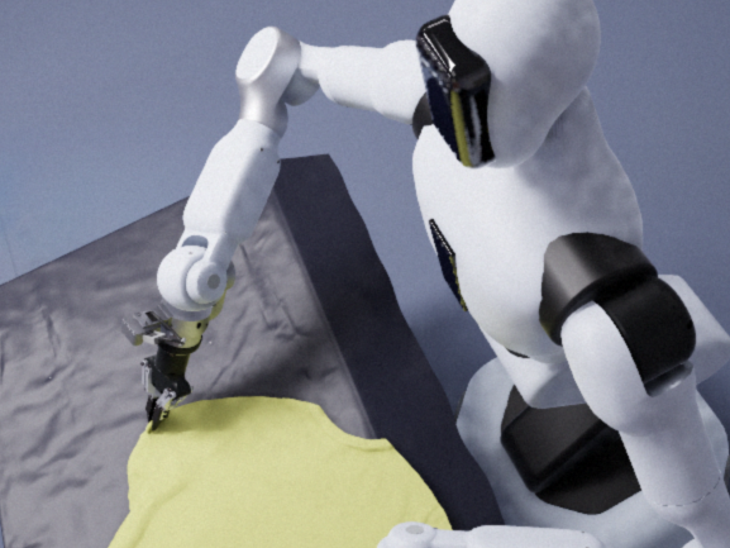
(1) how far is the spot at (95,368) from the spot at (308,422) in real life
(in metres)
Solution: Approximately 0.40 m.
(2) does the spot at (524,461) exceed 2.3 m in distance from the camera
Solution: Nope.
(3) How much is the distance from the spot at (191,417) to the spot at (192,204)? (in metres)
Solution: Approximately 0.37 m.
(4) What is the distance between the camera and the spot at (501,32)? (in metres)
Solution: Approximately 0.77 m.
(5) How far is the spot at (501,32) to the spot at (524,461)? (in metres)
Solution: Approximately 1.15 m.
